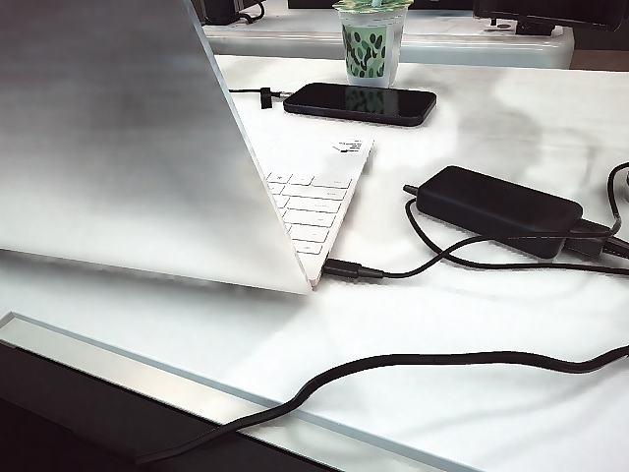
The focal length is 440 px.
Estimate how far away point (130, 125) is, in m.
0.156
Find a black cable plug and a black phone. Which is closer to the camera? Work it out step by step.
Black cable plug: at (337, 267), depth ≈ 27.3 cm
Black phone: at (376, 110), depth ≈ 47.3 cm
Depths: 27.3 < 47.3
Closer: black cable plug
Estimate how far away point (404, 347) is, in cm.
23.2
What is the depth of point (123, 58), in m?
0.129
